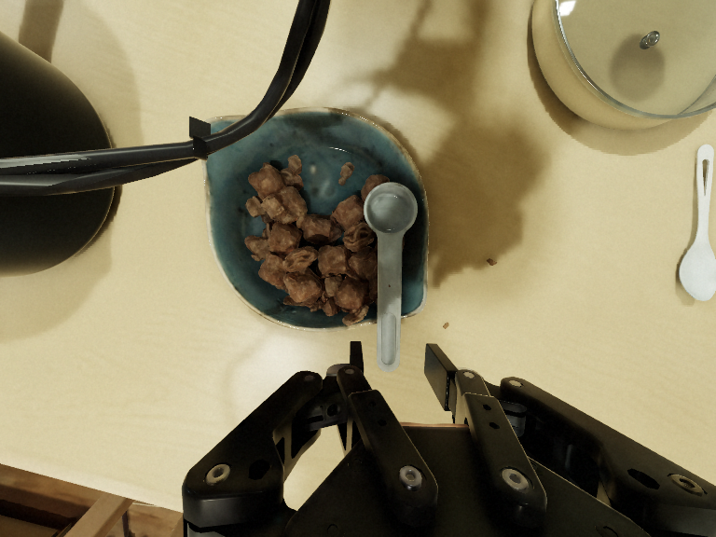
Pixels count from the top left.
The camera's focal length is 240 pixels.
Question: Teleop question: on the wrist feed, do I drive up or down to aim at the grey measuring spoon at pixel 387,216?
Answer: up

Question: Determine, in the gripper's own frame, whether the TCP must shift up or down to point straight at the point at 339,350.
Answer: down

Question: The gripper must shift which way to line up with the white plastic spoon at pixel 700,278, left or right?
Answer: right

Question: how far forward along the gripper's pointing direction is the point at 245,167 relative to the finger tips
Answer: ~62 millimetres

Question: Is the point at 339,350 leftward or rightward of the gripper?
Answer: left

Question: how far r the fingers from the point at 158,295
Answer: ~230 millimetres

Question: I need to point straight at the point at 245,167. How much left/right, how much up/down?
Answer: left 118 millimetres and up 139 millimetres

